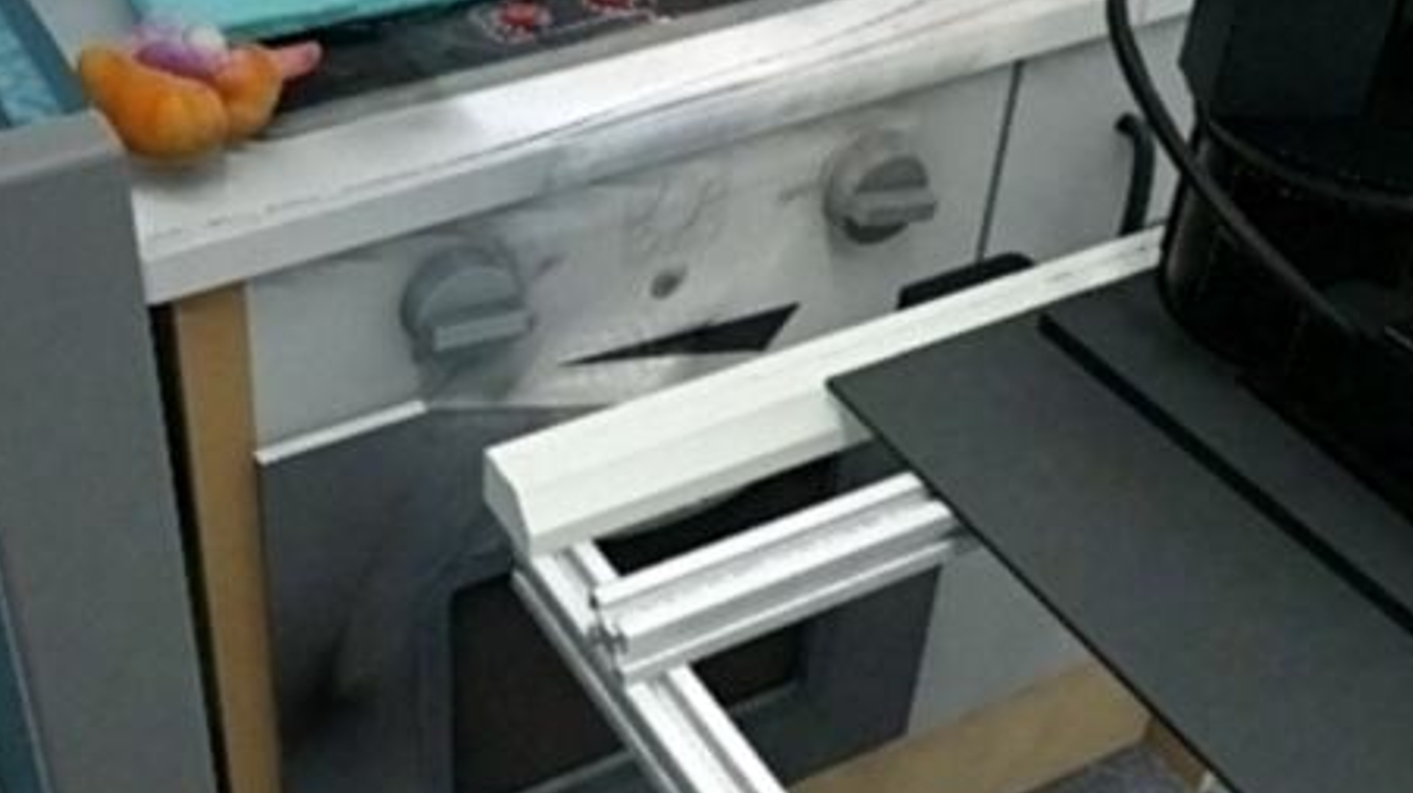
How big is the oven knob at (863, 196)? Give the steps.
Real span ≈ 4.2 cm
Endpoints: (824, 215), (923, 168)
Apparent span = sqrt((923 - 824)^2 + (215 - 168)^2) = 110 px
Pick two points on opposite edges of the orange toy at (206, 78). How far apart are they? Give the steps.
Real span ≈ 4.5 cm
Endpoints: (170, 12), (238, 137)
Apparent span = sqrt((238 - 170)^2 + (137 - 12)^2) = 142 px
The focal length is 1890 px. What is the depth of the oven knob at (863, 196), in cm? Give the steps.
Distance = focal length * real span / apparent span = 1890 * 4.2 / 110 = 72.2 cm
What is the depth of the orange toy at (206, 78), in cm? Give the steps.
Distance = focal length * real span / apparent span = 1890 * 4.5 / 142 = 59.9 cm
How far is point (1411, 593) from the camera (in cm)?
48.7
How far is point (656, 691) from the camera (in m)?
0.505
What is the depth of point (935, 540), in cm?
53.4
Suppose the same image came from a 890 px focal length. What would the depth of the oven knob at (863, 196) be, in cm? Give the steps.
Distance = focal length * real span / apparent span = 890 * 4.2 / 110 = 34.0 cm
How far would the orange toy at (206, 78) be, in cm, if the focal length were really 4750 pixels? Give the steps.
Distance = focal length * real span / apparent span = 4750 * 4.5 / 142 = 150.5 cm
